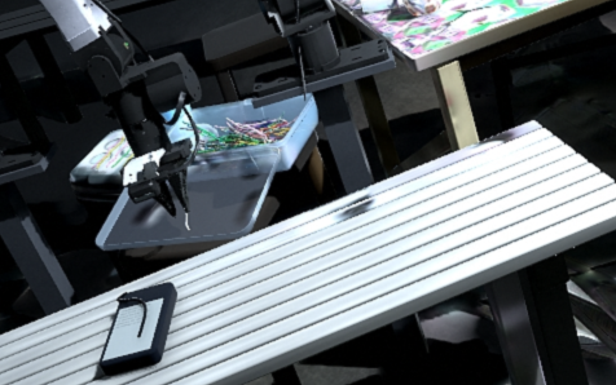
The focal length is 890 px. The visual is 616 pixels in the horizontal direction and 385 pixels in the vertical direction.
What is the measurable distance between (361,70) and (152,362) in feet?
1.623

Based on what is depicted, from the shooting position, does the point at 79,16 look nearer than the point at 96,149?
Yes

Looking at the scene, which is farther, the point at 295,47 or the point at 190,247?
the point at 190,247

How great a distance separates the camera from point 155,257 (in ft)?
4.378

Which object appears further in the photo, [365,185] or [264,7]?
[365,185]

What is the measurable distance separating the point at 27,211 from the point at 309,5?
566mm

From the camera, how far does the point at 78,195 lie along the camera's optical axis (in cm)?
177.7

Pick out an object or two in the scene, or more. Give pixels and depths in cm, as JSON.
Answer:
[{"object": "dark rectangular slab", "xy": [130, 348], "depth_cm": 103.6}]

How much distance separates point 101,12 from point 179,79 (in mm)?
142

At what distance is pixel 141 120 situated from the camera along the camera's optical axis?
127.8cm

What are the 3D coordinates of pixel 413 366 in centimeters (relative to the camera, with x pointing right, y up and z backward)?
(18.1, -29.8, -151.8)

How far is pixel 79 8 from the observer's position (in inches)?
47.04

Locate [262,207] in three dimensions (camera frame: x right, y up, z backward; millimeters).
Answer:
(-70, -23, -1359)

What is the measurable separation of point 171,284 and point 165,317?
2.58 inches

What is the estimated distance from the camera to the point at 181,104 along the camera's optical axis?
1.233 metres

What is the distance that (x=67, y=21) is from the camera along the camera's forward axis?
1203mm

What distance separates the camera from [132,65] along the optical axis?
1293 millimetres

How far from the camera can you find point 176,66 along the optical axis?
123.2 cm
